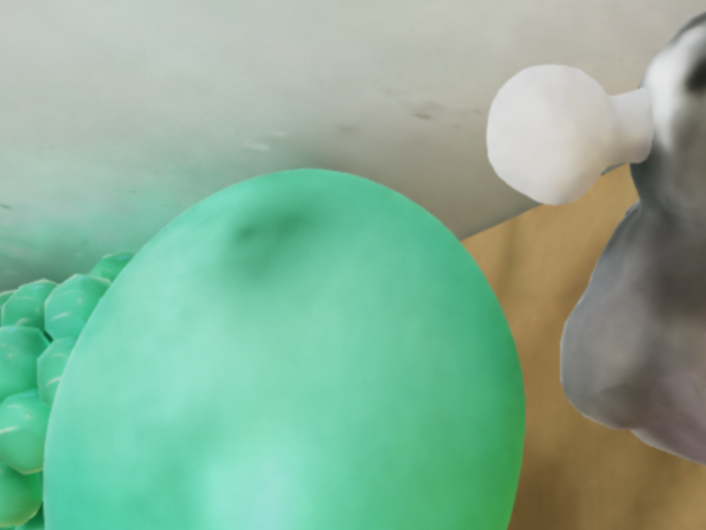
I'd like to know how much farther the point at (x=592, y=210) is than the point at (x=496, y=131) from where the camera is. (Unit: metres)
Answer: approximately 0.100m
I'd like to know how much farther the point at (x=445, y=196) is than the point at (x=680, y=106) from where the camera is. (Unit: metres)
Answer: approximately 0.121m
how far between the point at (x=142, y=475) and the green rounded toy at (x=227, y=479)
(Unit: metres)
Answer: approximately 0.010m
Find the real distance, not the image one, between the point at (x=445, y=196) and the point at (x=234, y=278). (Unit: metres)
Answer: approximately 0.096m
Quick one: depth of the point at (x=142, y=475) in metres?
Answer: approximately 0.422m
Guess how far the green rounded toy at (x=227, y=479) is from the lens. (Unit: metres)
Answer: approximately 0.419m
